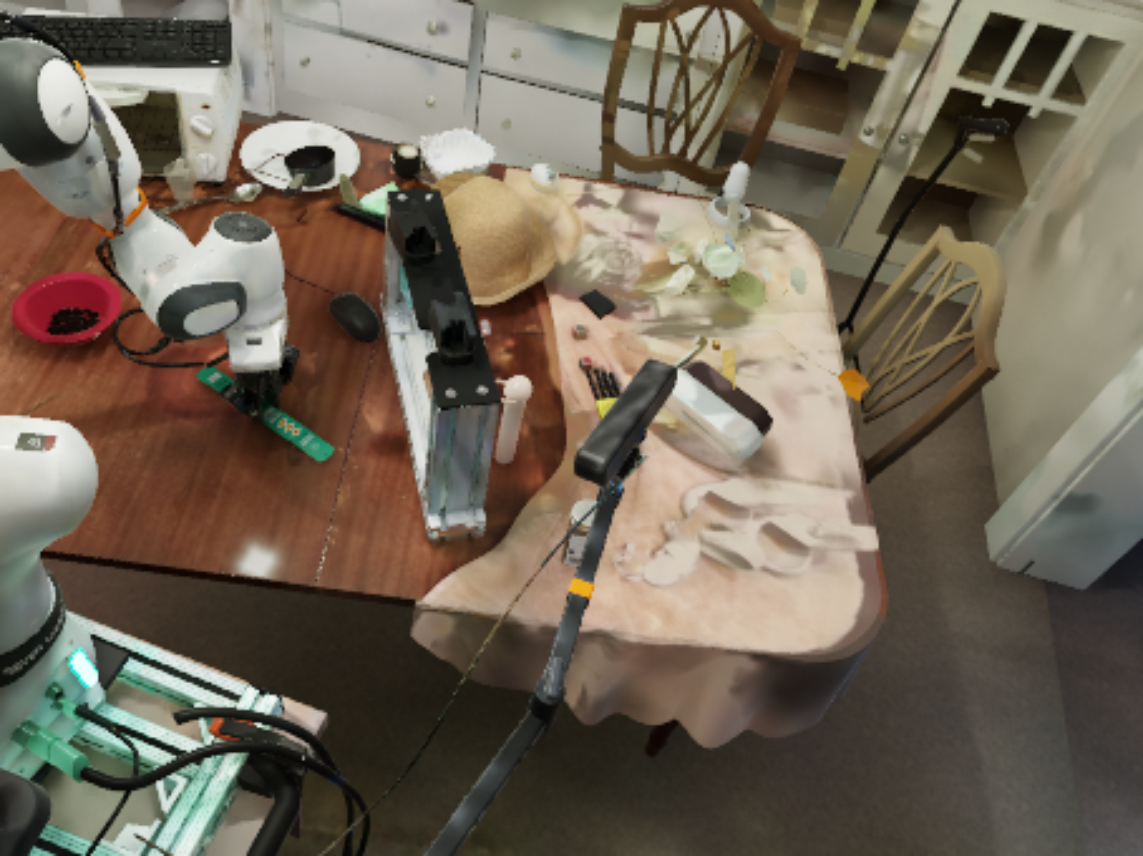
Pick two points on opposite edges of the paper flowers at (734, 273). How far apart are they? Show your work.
Physical span: about 13.7 cm
Edges: (725, 234), (743, 307)
Span in the image = sqrt((743 - 725)^2 + (307 - 234)^2) = 75 px
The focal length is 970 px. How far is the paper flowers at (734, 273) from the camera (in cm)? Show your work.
Distance from the camera = focal length * physical span / span in the image = 970 * 13.7 / 75 = 177.2 cm
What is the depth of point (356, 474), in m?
1.418
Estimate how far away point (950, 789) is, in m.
2.045
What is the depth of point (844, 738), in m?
2.085
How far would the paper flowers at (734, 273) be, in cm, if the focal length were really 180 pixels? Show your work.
Distance from the camera = focal length * physical span / span in the image = 180 * 13.7 / 75 = 32.9 cm
